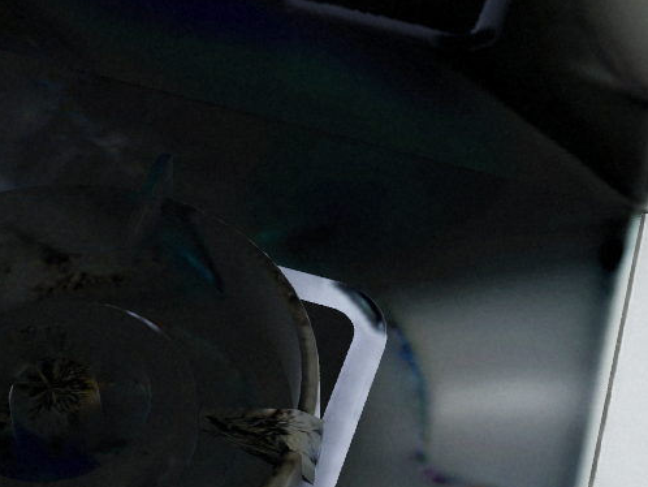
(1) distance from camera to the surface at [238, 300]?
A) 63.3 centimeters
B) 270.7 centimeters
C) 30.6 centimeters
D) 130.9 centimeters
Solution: A
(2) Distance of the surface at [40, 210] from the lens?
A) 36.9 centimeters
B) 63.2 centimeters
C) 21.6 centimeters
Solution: B
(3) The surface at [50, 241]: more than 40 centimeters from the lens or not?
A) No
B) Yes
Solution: B
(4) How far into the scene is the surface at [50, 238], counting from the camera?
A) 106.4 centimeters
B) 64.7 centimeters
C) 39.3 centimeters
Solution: B
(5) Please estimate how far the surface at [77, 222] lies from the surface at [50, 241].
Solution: 1.9 centimeters
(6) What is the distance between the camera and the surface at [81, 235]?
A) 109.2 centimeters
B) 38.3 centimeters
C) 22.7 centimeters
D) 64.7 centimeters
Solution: D
